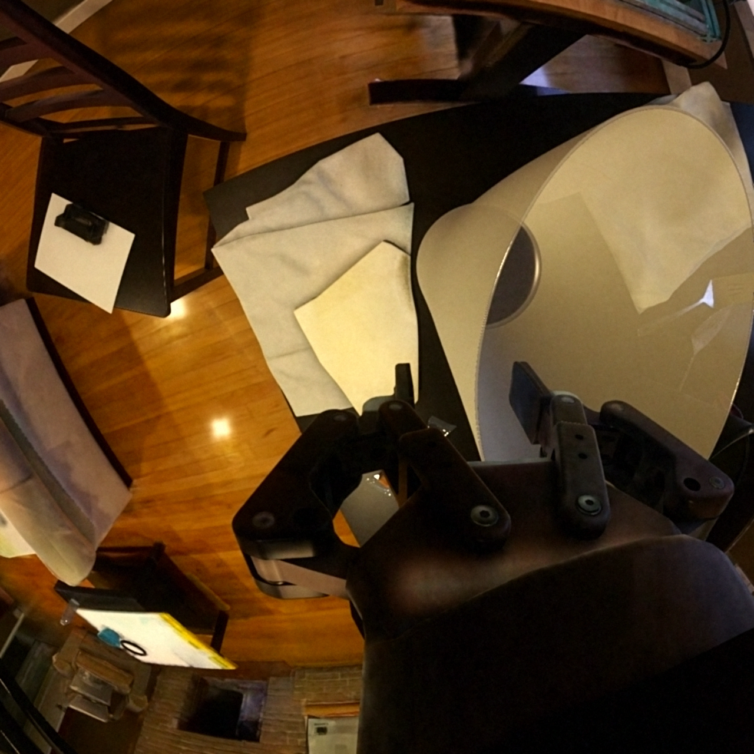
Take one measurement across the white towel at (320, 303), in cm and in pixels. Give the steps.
Real size ~ 20.4 cm
Endpoints: (256, 335), (410, 260)
Size in the image = sqrt((410 - 256)**2 + (335 - 260)**2) = 171 px
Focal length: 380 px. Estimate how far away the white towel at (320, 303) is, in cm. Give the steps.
Depth = focal length * real size / size in the image = 380 * 20.4 / 171 = 45.3 cm
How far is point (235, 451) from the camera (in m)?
1.47
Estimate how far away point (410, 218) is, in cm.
40.8
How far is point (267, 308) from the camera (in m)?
0.43
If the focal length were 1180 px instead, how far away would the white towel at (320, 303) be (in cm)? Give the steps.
Depth = focal length * real size / size in the image = 1180 * 20.4 / 171 = 140.8 cm
